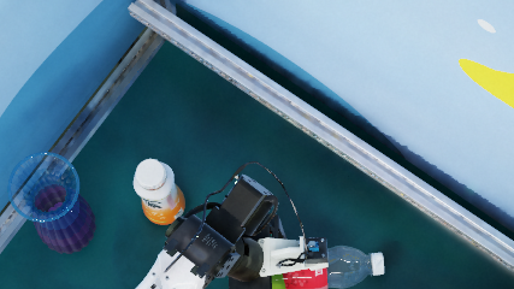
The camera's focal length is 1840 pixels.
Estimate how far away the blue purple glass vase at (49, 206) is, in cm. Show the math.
True size ~ 8.0 cm
Edges: (32, 221), (79, 181)
Size in pixels = sqrt((79 - 32)**2 + (221 - 181)**2) = 62 px
Distance = focal length * true size / size in pixels = 1840 * 8.0 / 62 = 237.4 cm
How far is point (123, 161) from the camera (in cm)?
265.7
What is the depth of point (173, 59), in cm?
268.8
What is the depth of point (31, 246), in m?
2.637
